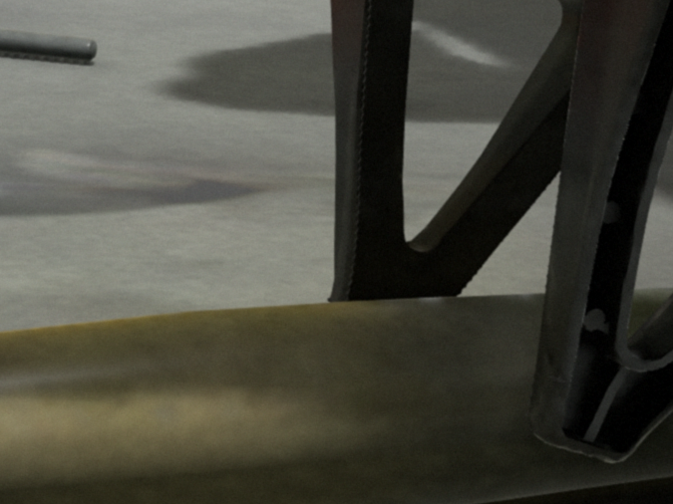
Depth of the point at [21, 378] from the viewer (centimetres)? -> 26.4 cm
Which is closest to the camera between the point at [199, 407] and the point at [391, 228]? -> the point at [199, 407]
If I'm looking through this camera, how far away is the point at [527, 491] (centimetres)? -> 30.0 cm
